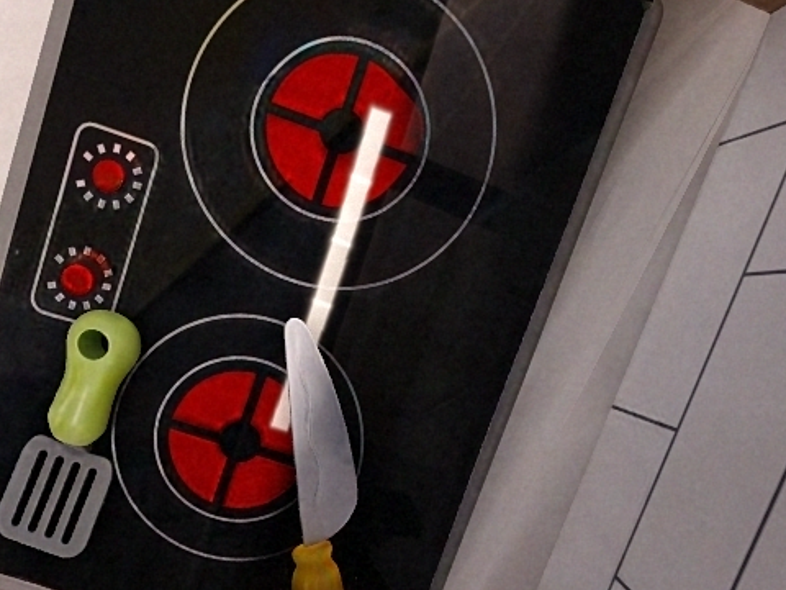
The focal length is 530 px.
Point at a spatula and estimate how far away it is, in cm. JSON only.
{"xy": [79, 390], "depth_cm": 17.0}
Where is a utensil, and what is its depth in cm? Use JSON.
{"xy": [321, 449], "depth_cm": 17.5}
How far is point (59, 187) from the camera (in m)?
0.180
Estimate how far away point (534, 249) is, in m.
0.184
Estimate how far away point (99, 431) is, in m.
0.177
